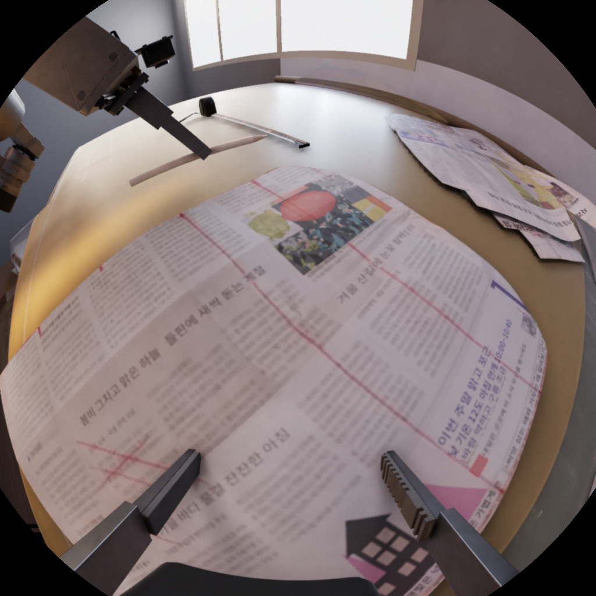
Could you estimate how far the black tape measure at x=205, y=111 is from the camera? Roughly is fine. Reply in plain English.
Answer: Close to 46 cm.
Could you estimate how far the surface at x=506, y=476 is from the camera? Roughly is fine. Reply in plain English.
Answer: Close to 8 cm.
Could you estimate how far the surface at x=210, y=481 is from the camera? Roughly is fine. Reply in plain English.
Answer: Close to 9 cm.
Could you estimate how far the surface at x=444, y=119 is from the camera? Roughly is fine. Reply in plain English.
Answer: Close to 52 cm.
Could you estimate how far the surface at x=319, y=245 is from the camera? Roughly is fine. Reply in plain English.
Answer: Close to 17 cm.
